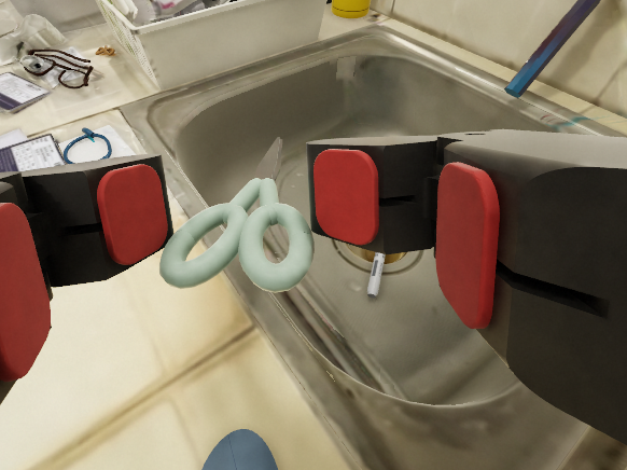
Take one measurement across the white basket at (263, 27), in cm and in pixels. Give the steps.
Physical span ~ 27.6 cm
Edge pixels: (110, 32), (318, 33)
Apparent span = sqrt((318 - 110)**2 + (33 - 32)**2) = 208 px
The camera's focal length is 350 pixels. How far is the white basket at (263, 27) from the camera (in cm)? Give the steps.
Depth = focal length * physical span / apparent span = 350 * 27.6 / 208 = 46.4 cm
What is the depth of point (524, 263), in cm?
5.9
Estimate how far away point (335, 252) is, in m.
0.429
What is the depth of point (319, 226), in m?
0.146
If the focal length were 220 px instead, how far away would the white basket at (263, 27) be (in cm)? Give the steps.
Depth = focal length * physical span / apparent span = 220 * 27.6 / 208 = 29.2 cm
